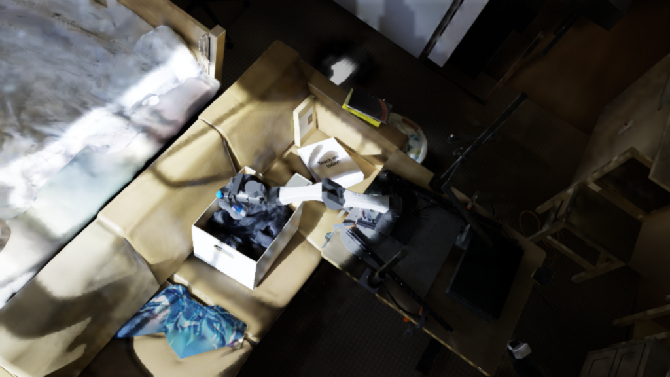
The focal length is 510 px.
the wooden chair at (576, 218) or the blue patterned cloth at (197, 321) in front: blue patterned cloth
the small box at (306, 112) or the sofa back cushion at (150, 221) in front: sofa back cushion
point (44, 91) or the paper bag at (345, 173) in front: point (44, 91)
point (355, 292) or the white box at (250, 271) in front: white box at (250, 271)
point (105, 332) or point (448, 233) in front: point (105, 332)
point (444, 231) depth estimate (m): 2.35
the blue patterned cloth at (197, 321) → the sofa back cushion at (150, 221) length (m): 0.49
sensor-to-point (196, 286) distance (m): 2.24
